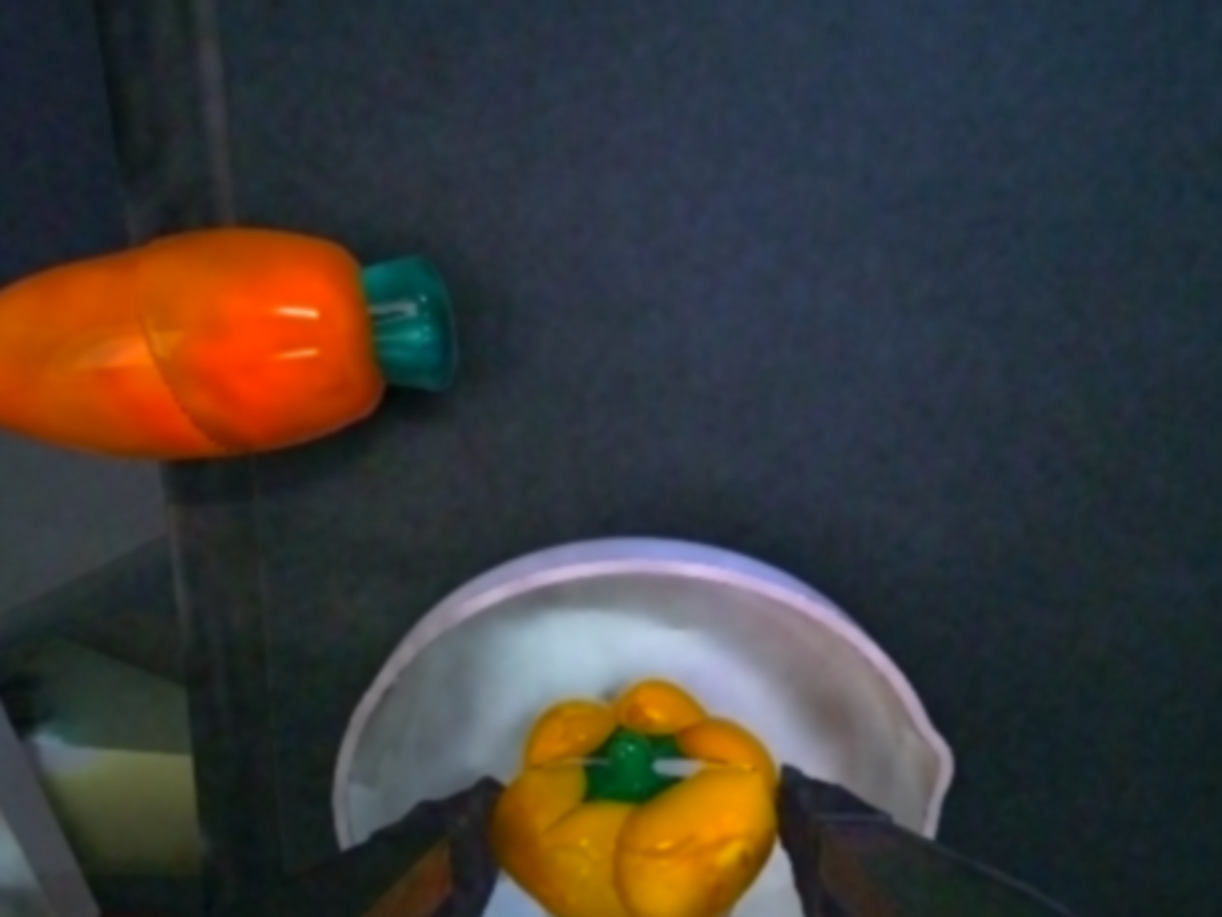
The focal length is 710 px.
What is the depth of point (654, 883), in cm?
11.5
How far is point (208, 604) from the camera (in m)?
0.163
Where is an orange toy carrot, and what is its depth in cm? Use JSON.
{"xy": [70, 349], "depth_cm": 10.9}
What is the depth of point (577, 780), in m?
0.127
